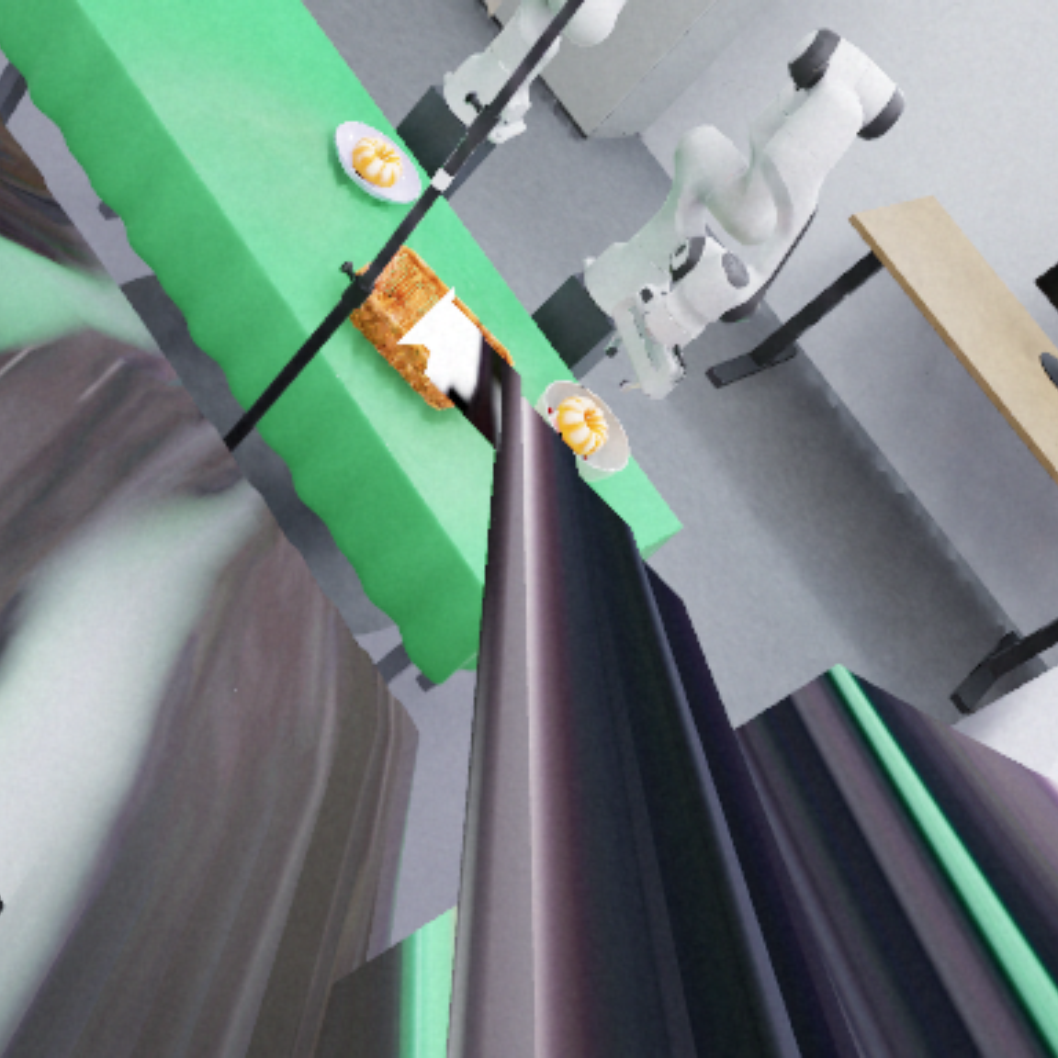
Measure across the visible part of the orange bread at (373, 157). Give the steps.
Actual size ≈ 10.6 cm
Opposite edges: (358, 142), (397, 181)
Size in the image = √((397 − 358)² + (181 − 142)²) = 55 px
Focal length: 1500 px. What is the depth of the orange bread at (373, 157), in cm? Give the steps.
Depth = focal length × actual size ÷ size in the image = 1500 × 10.6 ÷ 55 = 289.1 cm
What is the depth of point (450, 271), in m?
2.912
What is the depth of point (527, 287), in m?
4.575
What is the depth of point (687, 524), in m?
4.376
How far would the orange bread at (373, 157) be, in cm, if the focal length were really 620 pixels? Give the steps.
Depth = focal length × actual size ÷ size in the image = 620 × 10.6 ÷ 55 = 119.5 cm
